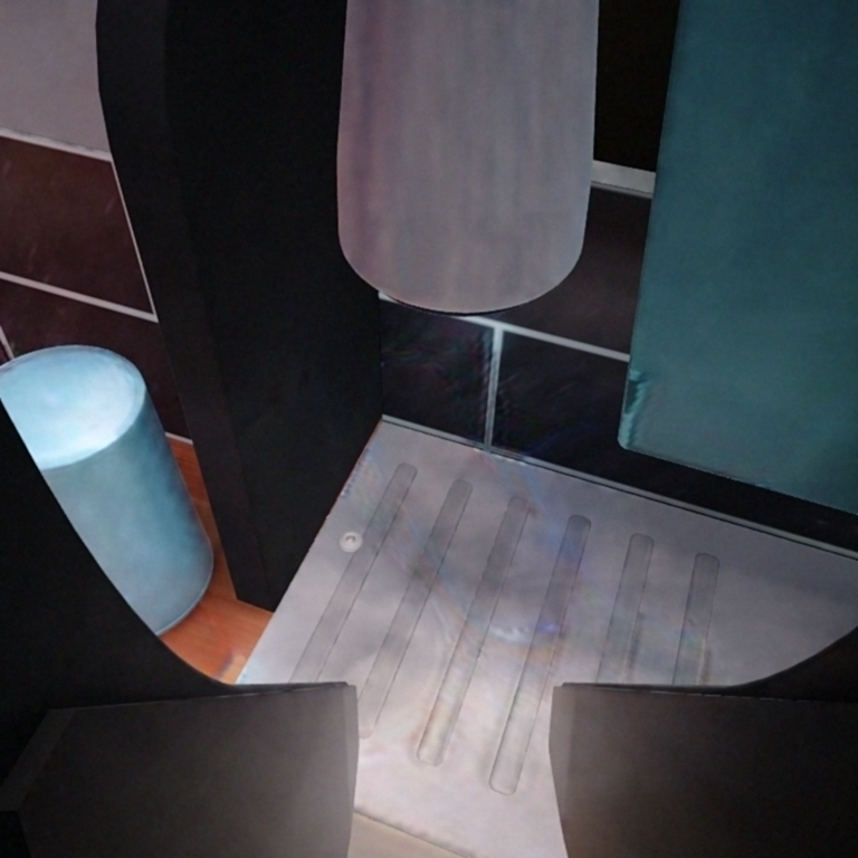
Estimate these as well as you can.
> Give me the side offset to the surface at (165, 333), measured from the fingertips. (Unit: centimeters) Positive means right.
-5.3
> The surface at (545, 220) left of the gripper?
nope
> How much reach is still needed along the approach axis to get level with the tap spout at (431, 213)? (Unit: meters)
0.014
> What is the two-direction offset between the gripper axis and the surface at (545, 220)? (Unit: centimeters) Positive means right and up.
(1.1, 6.4)
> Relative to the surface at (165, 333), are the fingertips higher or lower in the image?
lower
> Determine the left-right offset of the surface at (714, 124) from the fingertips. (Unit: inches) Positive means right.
1.6
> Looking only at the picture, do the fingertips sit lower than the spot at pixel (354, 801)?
nope
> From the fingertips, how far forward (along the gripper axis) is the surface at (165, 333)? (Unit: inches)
2.4
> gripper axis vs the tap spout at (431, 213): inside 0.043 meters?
nope
